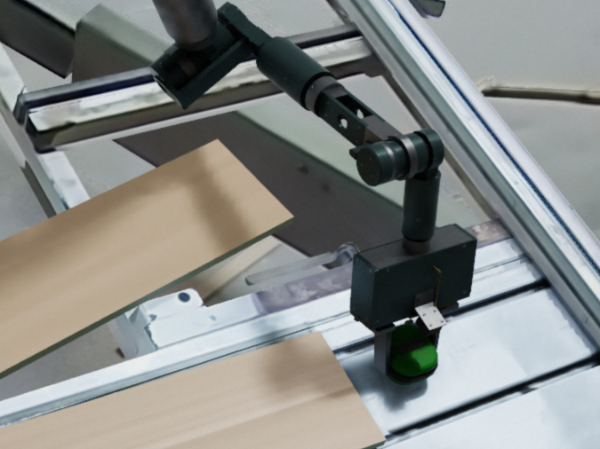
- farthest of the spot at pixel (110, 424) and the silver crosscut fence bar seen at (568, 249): The silver crosscut fence bar seen at (568, 249).
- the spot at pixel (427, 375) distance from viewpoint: 5.9 ft.
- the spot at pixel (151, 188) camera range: 6.2 ft.
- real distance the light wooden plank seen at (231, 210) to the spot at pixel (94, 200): 0.6 ft.
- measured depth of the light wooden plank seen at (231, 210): 6.2 ft.
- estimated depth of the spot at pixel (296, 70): 5.7 ft.
